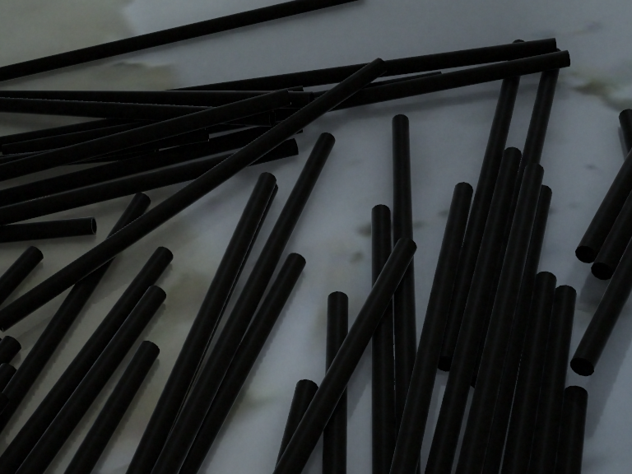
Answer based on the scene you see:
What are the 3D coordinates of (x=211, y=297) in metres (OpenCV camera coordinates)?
(-0.021, 0.012, 0.208)

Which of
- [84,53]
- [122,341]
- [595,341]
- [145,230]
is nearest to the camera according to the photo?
[595,341]

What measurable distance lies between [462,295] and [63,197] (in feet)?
0.32

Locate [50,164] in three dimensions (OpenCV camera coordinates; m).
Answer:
(-0.065, -0.018, 0.254)

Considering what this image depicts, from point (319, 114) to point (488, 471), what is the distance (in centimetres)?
11.0

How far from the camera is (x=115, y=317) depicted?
214 millimetres

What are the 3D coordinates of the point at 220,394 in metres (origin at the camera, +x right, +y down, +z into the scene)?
(-0.018, 0.029, 0.193)

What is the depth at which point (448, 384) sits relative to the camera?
7.36 inches

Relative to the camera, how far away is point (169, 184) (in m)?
0.25

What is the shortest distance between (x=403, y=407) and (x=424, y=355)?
11mm

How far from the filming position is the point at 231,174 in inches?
9.51

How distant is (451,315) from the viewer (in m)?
0.20

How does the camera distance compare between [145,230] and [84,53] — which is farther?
[84,53]

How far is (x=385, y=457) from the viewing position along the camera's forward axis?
0.584ft

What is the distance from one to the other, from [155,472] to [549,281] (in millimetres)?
85

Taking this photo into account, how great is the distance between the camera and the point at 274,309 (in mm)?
210

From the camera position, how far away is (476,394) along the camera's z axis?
182 mm

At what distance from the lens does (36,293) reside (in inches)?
8.54

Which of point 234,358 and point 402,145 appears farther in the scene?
point 402,145

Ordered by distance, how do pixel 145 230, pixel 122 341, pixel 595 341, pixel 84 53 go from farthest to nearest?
pixel 84 53
pixel 145 230
pixel 122 341
pixel 595 341

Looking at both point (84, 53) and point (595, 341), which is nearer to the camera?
point (595, 341)

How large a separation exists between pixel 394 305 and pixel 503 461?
4.3 cm

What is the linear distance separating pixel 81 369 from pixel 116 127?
8.5 cm
